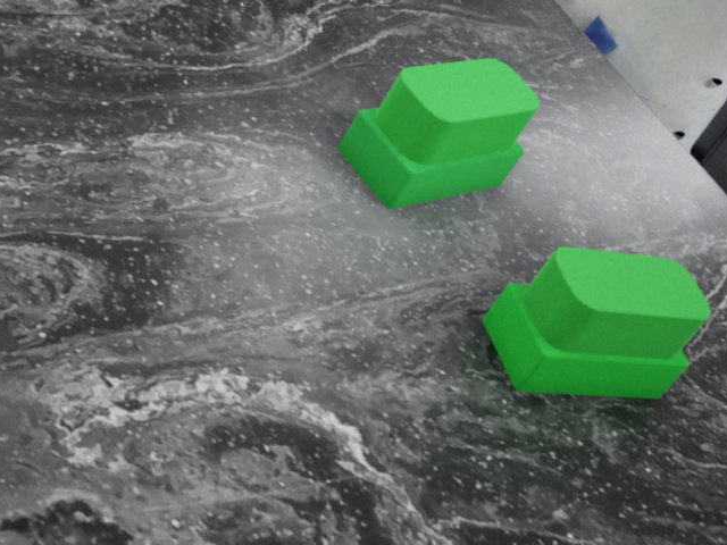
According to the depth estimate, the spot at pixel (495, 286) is 54.4 cm from the camera.
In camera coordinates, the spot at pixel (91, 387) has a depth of 42.5 cm.
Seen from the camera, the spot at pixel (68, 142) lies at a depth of 49.3 cm.
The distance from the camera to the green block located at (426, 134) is 53.3 cm.
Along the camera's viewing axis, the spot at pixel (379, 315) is 50.4 cm out.
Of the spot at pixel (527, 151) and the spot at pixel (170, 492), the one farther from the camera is the spot at pixel (527, 151).
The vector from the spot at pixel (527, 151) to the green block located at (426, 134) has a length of 9.4 cm.
